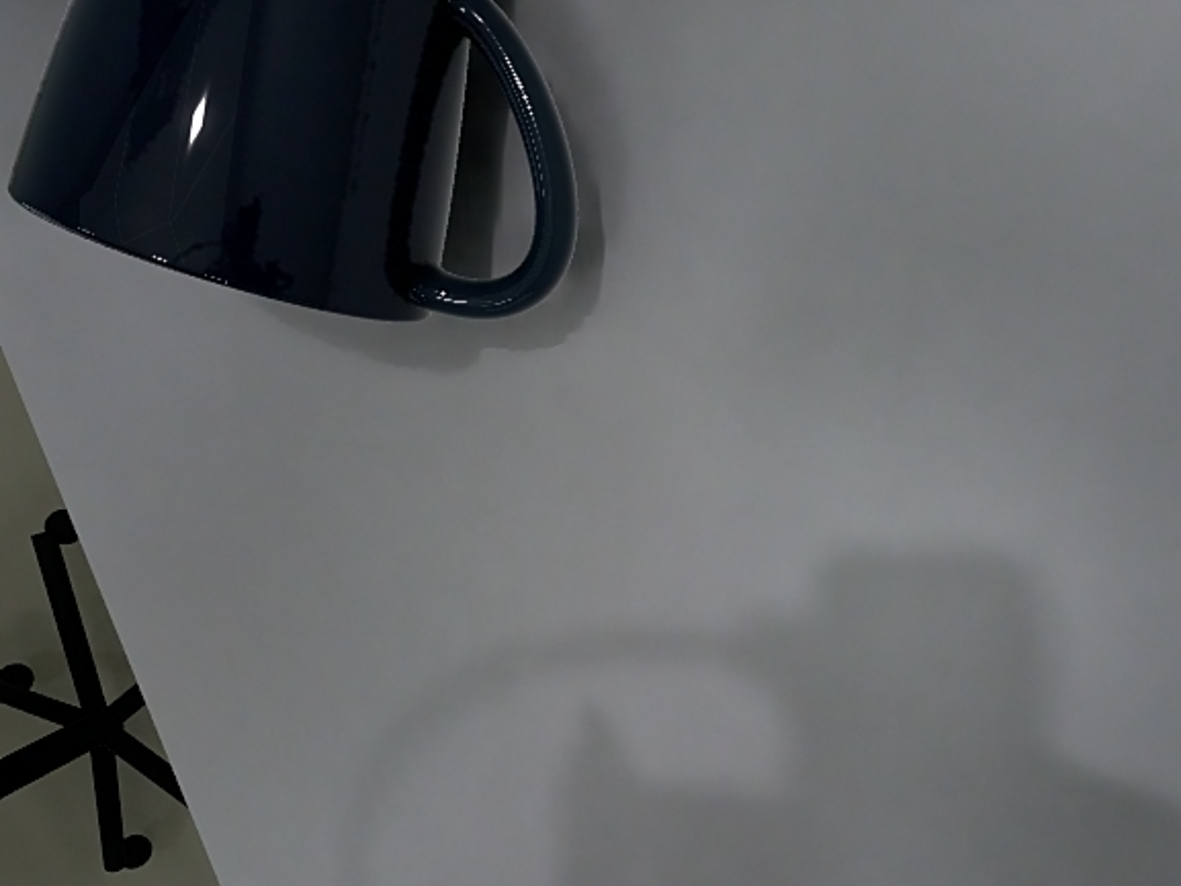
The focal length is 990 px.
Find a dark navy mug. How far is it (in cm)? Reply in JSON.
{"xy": [316, 134], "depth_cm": 18.3}
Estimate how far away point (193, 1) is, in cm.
17.4
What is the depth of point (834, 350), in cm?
22.0
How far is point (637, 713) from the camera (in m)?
0.267
